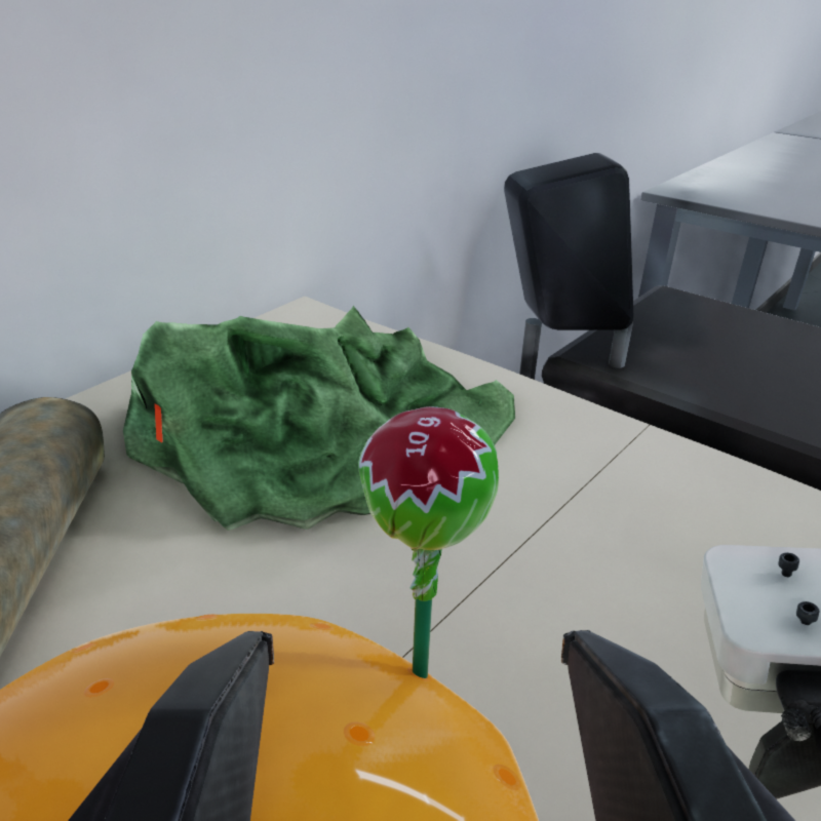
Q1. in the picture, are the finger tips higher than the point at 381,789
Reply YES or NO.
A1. YES.

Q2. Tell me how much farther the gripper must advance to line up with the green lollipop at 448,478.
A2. 3 cm.

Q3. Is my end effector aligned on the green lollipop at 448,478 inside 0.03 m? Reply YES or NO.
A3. YES.

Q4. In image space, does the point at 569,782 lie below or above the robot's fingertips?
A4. Below.

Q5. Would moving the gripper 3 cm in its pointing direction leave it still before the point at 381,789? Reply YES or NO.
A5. NO.

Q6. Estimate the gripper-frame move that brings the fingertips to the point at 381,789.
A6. Left: 1 cm; down: 4 cm; forward: 1 cm.

